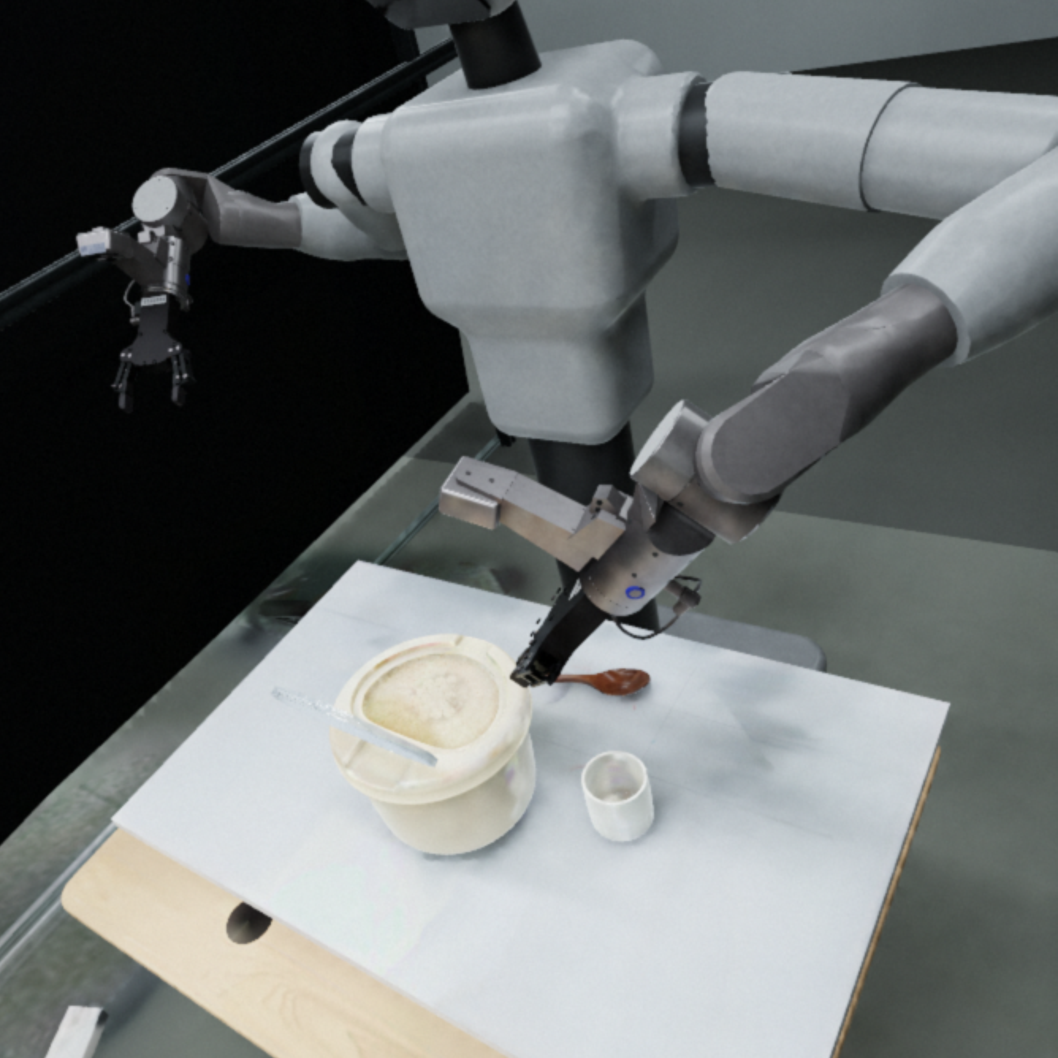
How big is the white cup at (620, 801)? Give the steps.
Real size ~ 8.7 cm
Edge pixels: (608, 752), (630, 840)
Size in the image = sqrt((630 - 608)**2 + (840 - 752)**2) = 91 px
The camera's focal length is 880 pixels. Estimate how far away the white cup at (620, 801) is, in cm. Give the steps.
Distance from the camera = focal length * real size / size in the image = 880 * 8.7 / 91 = 84.1 cm
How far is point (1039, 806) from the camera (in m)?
1.479
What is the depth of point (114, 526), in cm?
202.4
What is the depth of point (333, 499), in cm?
265.1
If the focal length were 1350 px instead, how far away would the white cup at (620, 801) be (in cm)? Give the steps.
Distance from the camera = focal length * real size / size in the image = 1350 * 8.7 / 91 = 129.1 cm
